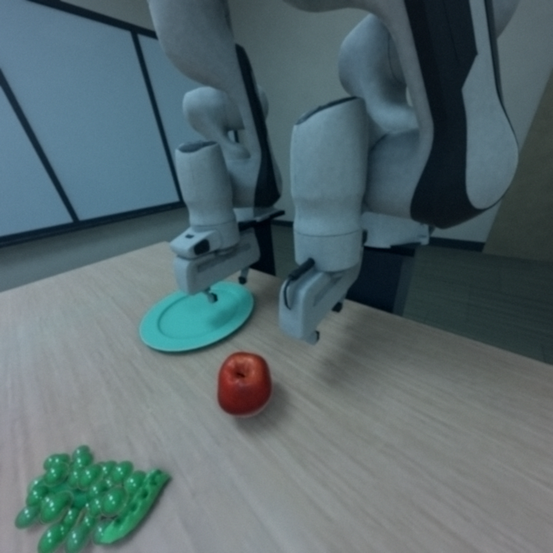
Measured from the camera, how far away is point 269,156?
0.409 meters

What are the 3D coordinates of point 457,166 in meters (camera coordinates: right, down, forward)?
(0.150, -0.091, 0.177)

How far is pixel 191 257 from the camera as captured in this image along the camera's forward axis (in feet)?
1.205

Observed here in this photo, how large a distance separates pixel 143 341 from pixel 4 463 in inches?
8.02

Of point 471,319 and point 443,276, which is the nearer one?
point 471,319

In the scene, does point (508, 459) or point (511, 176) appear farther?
point (508, 459)

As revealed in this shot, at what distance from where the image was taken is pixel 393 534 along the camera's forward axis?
7.27 inches

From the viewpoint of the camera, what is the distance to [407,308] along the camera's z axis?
147.3 centimetres

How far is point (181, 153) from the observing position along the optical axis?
338mm

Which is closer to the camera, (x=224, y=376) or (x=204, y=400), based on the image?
(x=224, y=376)

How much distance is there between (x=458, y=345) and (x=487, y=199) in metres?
0.267

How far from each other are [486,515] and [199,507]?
26.2 centimetres

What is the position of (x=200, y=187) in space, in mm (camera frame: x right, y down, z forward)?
(-125, -146, 351)

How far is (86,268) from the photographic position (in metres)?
0.813

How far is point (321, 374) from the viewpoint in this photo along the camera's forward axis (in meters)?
0.327

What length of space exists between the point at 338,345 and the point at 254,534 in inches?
9.78

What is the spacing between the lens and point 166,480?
23.1 centimetres

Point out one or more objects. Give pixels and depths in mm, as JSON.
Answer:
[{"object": "red apple", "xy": [245, 393], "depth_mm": 246}]
